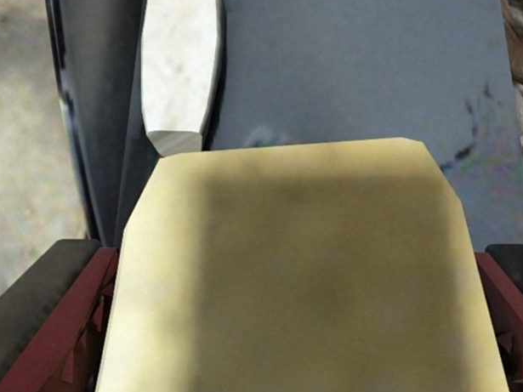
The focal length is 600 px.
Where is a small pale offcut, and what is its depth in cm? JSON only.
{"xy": [178, 0], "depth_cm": 17.6}
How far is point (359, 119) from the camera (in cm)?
19.0
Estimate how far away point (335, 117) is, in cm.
19.1
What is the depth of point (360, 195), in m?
0.056
